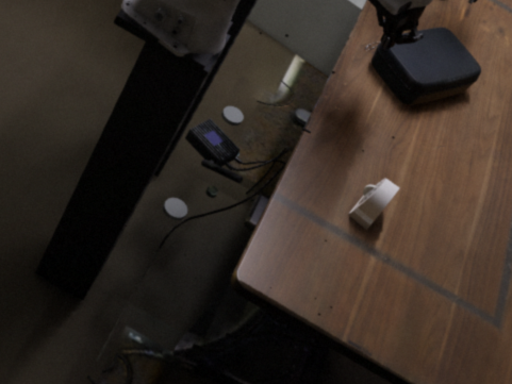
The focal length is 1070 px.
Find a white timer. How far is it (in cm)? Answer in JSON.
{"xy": [365, 207], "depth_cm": 199.6}
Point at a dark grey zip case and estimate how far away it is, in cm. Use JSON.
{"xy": [434, 62], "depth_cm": 235.3}
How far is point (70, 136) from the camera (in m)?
3.055
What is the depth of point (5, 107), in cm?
303.0
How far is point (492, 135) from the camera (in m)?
2.384
